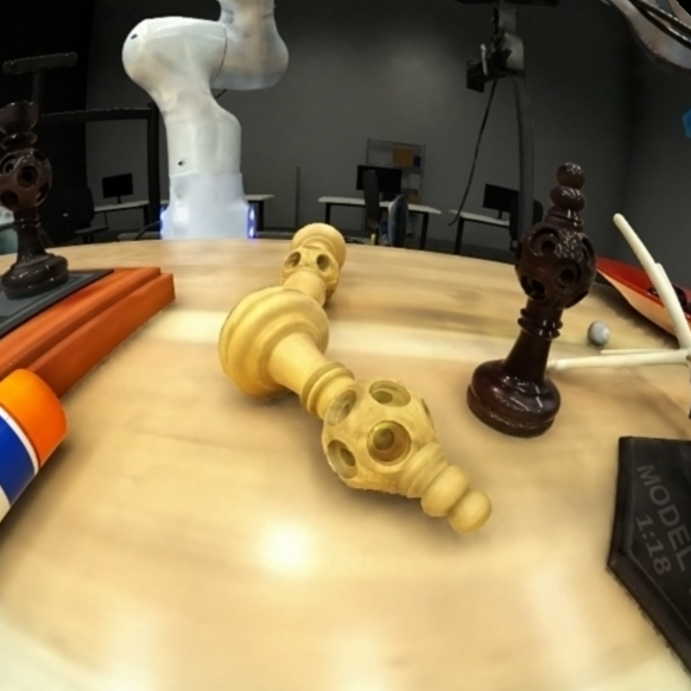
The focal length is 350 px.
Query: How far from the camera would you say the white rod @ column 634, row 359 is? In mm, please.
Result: 97 millimetres
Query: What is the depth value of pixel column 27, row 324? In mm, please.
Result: 75 millimetres
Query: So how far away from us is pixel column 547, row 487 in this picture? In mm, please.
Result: 68 millimetres
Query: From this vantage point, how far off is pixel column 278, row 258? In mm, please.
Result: 231 millimetres
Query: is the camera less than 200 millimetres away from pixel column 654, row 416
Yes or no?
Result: Yes
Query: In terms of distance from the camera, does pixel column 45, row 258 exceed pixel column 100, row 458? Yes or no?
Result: Yes
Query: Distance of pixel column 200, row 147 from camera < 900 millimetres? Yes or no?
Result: Yes
